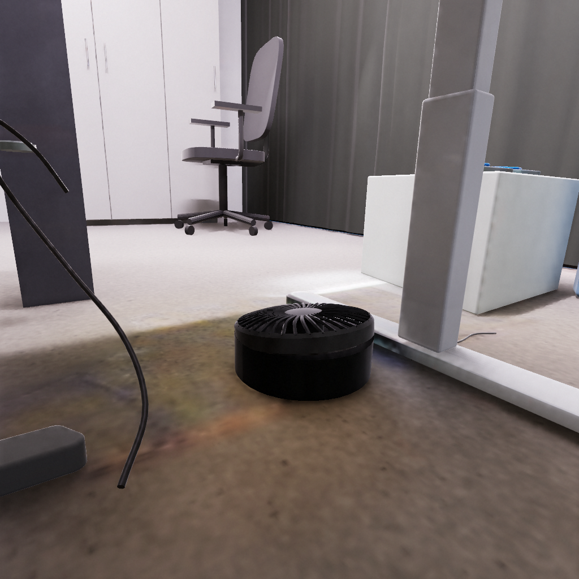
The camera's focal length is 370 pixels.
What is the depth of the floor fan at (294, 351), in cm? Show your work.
Real size ≈ 19.2 cm
Edge pixels: (234, 351), (372, 351)
Size in pixels = 372 - 234 = 138 px
Distance = focal length × real size / size in pixels = 370 × 19.2 / 138 = 51.5 cm
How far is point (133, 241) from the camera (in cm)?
183.2
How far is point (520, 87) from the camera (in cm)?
144.9
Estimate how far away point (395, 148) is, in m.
1.998
